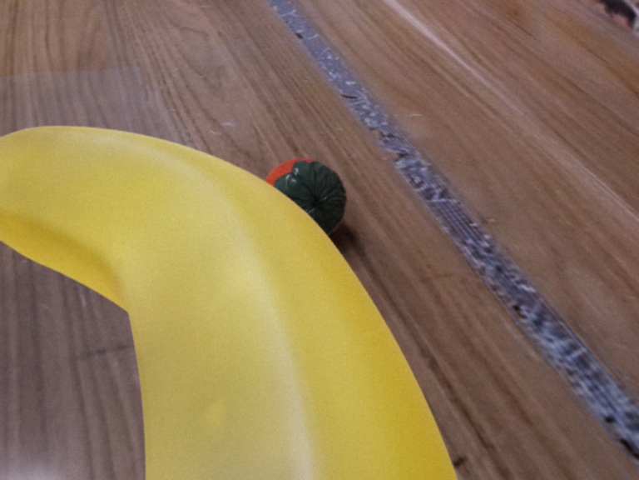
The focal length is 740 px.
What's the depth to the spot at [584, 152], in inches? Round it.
Roughly 18 inches.

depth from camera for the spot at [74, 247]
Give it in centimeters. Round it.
Roughly 13 centimeters.

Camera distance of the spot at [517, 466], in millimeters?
Roughly 272 millimeters.

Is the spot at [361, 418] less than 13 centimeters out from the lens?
Yes.

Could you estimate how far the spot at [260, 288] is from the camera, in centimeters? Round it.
Roughly 10 centimeters.

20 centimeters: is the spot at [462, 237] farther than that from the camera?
Yes.

